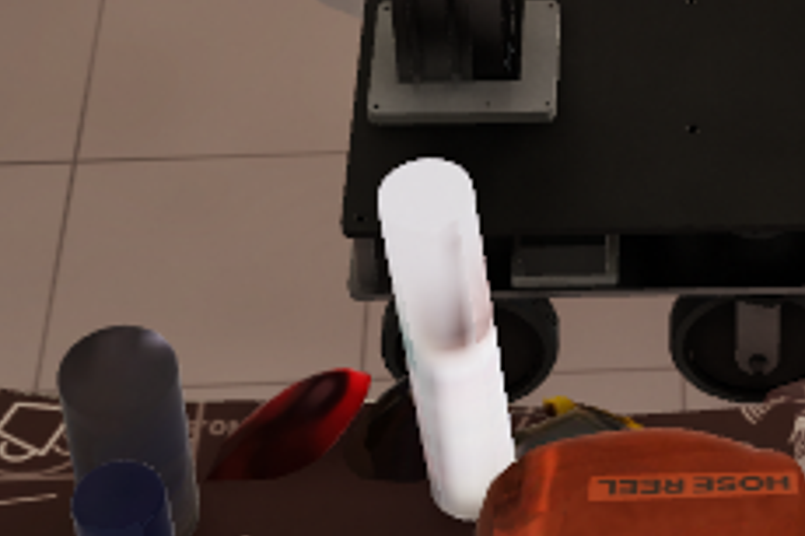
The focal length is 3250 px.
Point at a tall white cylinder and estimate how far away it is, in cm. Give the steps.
Position in the image: (446, 201)
Endpoints: (406, 345), (492, 331)
Apparent span = √((492 − 406)² + (345 − 331)²) = 87 px
Real span ≈ 6.2 cm
Depth = focal length × real span / apparent span = 3250 × 6.2 / 87 = 231.6 cm
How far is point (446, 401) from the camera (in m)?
2.35
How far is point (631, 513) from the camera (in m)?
2.32
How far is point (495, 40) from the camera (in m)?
3.27
